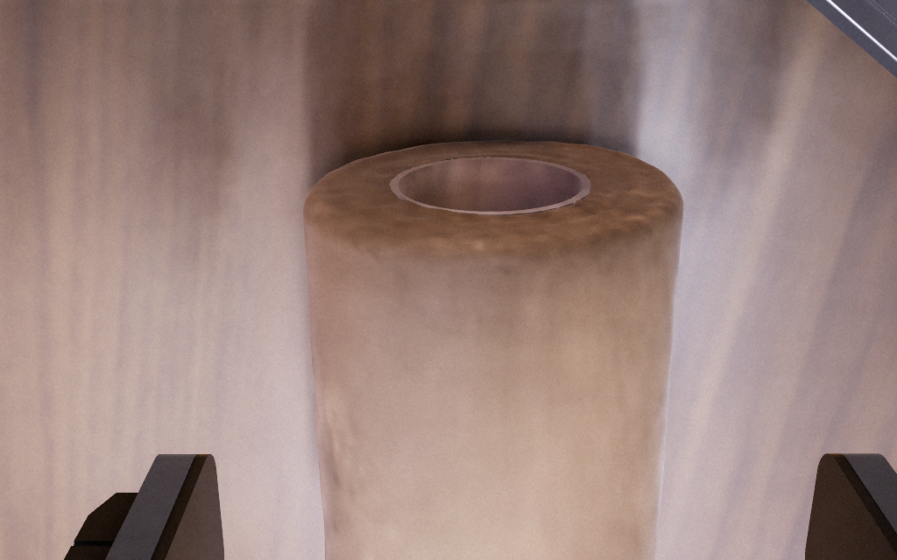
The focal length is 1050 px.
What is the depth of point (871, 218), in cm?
19.7
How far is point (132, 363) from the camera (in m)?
0.207
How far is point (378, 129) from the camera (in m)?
0.191
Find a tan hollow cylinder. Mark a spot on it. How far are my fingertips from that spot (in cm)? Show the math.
Where the fingertips would meet: pixel (513, 493), depth ≈ 14.7 cm
Tan hollow cylinder: pixel (558, 297), depth ≈ 14.0 cm
Forward = object depth - fingertip depth = 14.0 - 14.7 = -0.7 cm
Right of the fingertips ≈ 0.5 cm
Down from the fingertips ≈ -2.8 cm
Total distance = sqrt(forward^2 + right^2 + down^2) = sqrt((-0.7)^2 + 0.5^2 + (-2.8)^2) = 2.9 cm
